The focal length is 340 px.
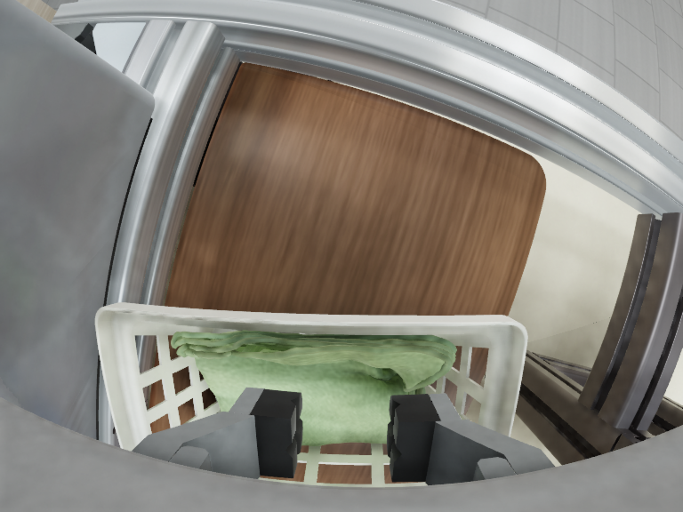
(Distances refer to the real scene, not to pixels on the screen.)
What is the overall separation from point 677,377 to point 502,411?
463mm

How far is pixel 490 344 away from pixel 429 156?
0.301 ft

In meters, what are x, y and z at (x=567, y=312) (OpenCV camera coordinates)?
(0.227, 0.057, 0.290)

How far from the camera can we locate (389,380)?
15.0cm

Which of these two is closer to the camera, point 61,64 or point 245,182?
point 61,64

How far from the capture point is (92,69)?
76 mm

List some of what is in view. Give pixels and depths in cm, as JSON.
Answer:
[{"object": "white basket", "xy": [122, 316], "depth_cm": 10.6}]

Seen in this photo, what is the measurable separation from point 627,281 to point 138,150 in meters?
0.260

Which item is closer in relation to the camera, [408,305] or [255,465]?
[255,465]

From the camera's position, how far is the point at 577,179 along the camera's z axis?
281 millimetres

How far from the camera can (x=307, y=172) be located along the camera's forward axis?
157mm

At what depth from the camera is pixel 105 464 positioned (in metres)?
0.032

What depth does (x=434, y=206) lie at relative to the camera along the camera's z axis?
0.516 feet

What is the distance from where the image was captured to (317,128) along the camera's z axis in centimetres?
15.6

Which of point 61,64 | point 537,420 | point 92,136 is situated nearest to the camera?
point 61,64

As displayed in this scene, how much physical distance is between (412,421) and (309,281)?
0.101m

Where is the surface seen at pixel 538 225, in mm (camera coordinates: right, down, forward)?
(184, -29, 285)

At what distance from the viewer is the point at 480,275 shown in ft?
0.521
